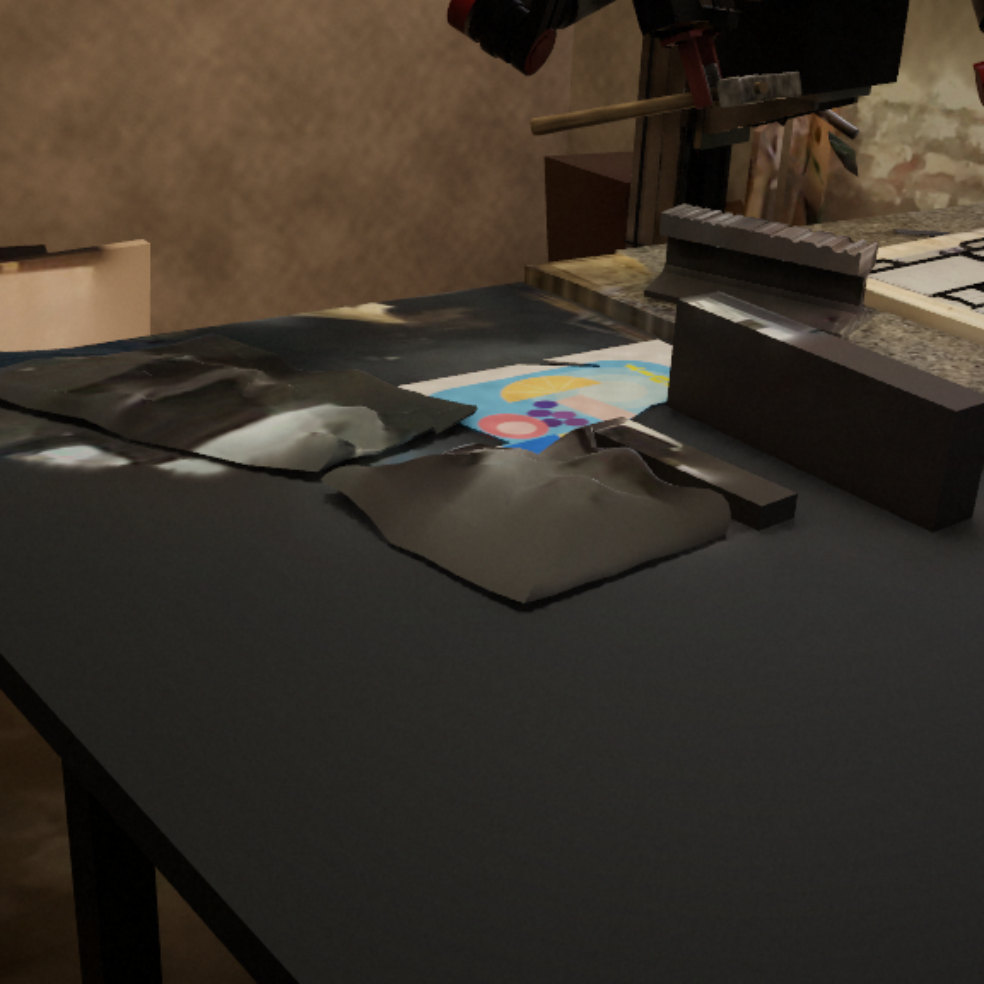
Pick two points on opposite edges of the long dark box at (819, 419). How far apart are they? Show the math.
Physical span ≈ 12.0 cm
Endpoints: (800, 469), (850, 341)
Apparent span = sqrt((850 - 800)^2 + (469 - 341)^2) = 137 px
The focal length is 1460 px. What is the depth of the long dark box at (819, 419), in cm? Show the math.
Distance from the camera = focal length * physical span / apparent span = 1460 * 12.0 / 137 = 127.9 cm
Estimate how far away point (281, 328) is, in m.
1.523
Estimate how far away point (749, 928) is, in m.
0.738
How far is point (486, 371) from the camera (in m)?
1.445
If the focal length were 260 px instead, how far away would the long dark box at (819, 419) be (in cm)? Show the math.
Distance from the camera = focal length * physical span / apparent span = 260 * 12.0 / 137 = 22.8 cm
